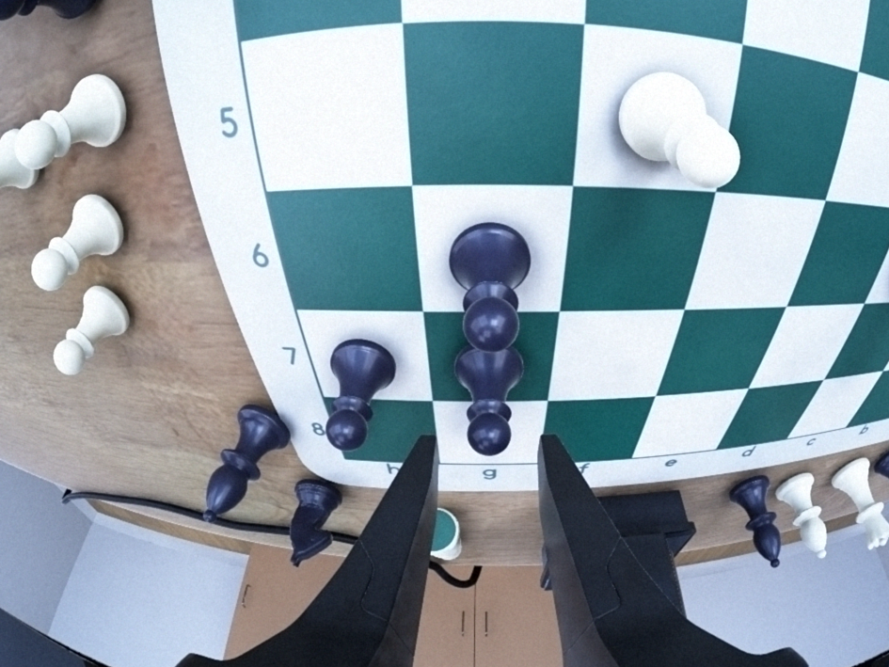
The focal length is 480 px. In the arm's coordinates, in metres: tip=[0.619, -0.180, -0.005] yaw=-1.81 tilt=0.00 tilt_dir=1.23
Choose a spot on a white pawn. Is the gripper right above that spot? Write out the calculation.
White pawn: pixel (55, 133)
Going straight down, the gripper lands at: (487, 360)
Offset right in the picture ≈ -0.102 m
Offset up in the picture ≈ 0.085 m
Picture right, in the arm's axes = (cos(yaw), sin(yaw)) = (cos(-1.81), sin(-1.81)) = (-0.237, -0.972)
Picture up, in the arm's axes = (-sin(yaw), cos(yaw)) = (0.972, -0.237)
Move = offset right × picture right + offset up × picture up = -0.102 × (-0.237, -0.972) + 0.085 × (0.972, -0.237) = (0.107, 0.079) m
Goal = tip + move = (0.619, -0.180) + (0.107, 0.079) = (0.726, -0.101) m
Distance to move = √(0.107² + 0.079²) = 0.133 m
Lined up (within 0.02 m)? 0.133 ≥ 0.02, so no
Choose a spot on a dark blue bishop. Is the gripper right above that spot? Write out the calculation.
Dark blue bishop: pixel (257, 440)
Going straight down, the gripper lands at: (487, 360)
Offset right in the picture ≈ -0.083 m
Offset up in the picture ≈ -0.035 m
Picture right, in the arm's axes = (cos(yaw), sin(yaw)) = (cos(-1.81), sin(-1.81)) = (-0.237, -0.972)
Picture up, in the arm's axes = (-sin(yaw), cos(yaw)) = (0.972, -0.237)
Move = offset right × picture right + offset up × picture up = -0.083 × (-0.237, -0.972) + (-0.035) × (0.972, -0.237) = (-0.014, 0.089) m
Goal = tip + move = (0.619, -0.180) + (-0.014, 0.089) = (0.605, -0.091) m
Distance to move = √((-0.014)² + 0.089²) = 0.090 m
Lined up (within 0.02 m)? 0.090 ≥ 0.02, so no
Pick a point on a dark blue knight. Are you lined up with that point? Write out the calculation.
Dark blue knight: pixel (302, 536)
Going straight down, the gripper lands at: (487, 360)
Offset right in the picture ≈ -0.077 m
Offset up in the picture ≈ -0.086 m
Picture right, in the arm's axes = (cos(yaw), sin(yaw)) = (cos(-1.81), sin(-1.81)) = (-0.237, -0.972)
Picture up, in the arm's axes = (-sin(yaw), cos(yaw)) = (0.972, -0.237)
Move = offset right × picture right + offset up × picture up = -0.077 × (-0.237, -0.972) + (-0.086) × (0.972, -0.237) = (-0.065, 0.095) m
Goal = tip + move = (0.619, -0.180) + (-0.065, 0.095) = (0.554, -0.085) m
Distance to move = √((-0.065)² + 0.095²) = 0.115 m
Lined up (within 0.02 m)? 0.115 ≥ 0.02, so no
